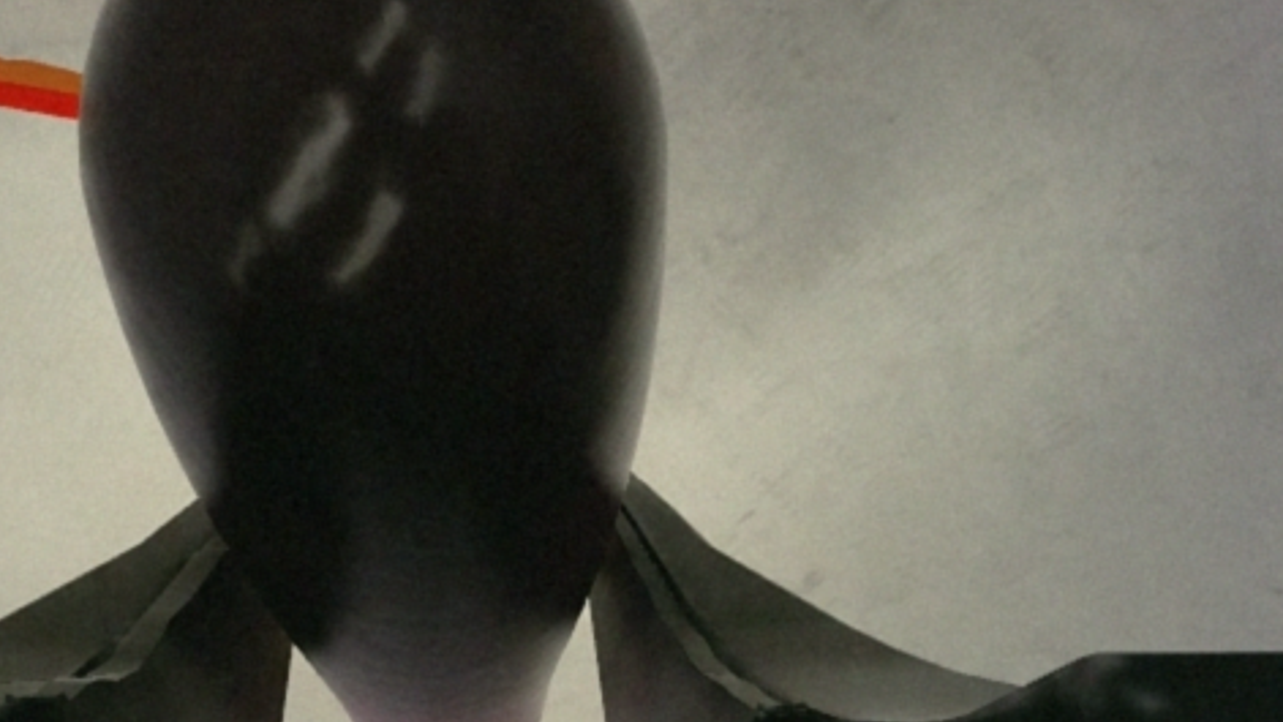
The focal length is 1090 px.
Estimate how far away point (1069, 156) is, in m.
0.305
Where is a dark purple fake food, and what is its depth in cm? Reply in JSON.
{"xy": [429, 390], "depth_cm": 7.2}
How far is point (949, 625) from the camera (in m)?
0.388
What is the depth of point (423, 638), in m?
0.105
